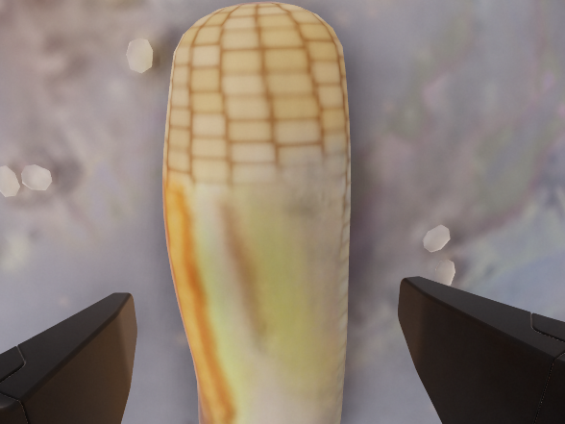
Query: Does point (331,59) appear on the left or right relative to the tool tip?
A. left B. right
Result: B
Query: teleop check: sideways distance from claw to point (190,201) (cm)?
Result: left by 1.7cm
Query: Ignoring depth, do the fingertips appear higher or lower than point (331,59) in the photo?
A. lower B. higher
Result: A
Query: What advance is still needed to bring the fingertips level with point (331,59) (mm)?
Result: 9mm
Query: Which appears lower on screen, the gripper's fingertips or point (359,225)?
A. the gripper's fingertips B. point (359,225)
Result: A
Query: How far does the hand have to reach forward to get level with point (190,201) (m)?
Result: 0.007m
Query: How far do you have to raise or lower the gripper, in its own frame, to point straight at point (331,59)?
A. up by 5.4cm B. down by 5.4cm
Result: A
